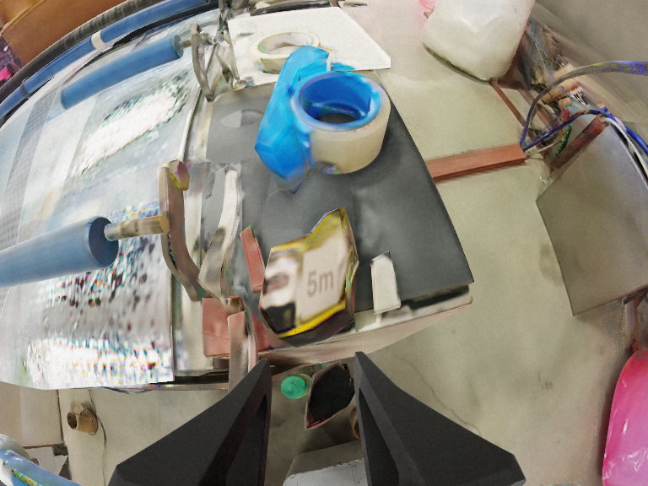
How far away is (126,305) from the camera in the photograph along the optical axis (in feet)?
0.67

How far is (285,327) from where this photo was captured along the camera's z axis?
171mm

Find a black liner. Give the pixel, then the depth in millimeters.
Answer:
(340, 393), 612 millimeters

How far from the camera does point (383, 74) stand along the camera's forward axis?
5.028ft

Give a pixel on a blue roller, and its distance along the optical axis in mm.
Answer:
(67, 256), 131 mm

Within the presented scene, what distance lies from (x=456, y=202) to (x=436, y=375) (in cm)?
72.0

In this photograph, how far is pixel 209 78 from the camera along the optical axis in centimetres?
35.3

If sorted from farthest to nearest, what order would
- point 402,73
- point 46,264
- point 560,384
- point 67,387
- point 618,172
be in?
point 402,73 > point 560,384 > point 618,172 > point 67,387 > point 46,264

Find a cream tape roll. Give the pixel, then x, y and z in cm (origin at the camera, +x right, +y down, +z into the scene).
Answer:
[292, 35], at (-4.7, -30.6, 34.0)

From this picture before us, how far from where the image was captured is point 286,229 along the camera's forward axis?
24.0 cm

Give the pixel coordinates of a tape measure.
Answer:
(324, 278)

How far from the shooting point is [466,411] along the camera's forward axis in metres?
0.80

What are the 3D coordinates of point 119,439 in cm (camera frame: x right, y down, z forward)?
(-84.0, 80.5, 75.0)

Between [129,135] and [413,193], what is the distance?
36.0 centimetres

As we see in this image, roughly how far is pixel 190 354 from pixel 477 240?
1.15 m

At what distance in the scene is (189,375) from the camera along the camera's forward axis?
2.891ft

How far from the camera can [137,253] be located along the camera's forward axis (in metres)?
0.23

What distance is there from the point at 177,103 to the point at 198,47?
8.3 cm

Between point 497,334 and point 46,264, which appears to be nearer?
point 46,264

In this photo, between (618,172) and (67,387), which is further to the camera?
(618,172)

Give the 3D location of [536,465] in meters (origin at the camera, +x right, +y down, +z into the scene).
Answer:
(0.853, 0.893, 0.656)

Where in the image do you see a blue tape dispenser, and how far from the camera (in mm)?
(280,135), 216 mm
